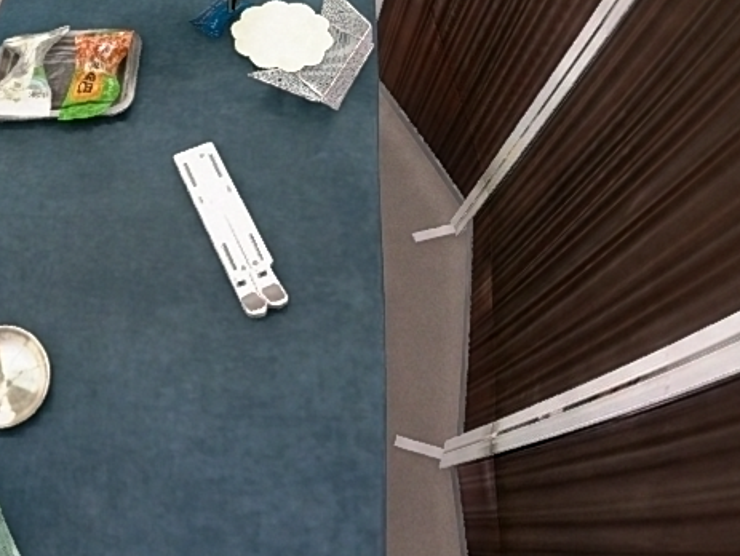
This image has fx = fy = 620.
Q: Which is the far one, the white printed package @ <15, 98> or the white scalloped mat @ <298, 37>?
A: white scalloped mat
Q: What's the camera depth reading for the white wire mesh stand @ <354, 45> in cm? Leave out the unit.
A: 103.2
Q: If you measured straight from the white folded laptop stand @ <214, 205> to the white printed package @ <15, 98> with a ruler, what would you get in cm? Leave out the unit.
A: 38.0
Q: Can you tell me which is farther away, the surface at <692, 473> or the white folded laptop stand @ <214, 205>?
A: white folded laptop stand @ <214, 205>
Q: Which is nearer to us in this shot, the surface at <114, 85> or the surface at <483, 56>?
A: surface at <114, 85>
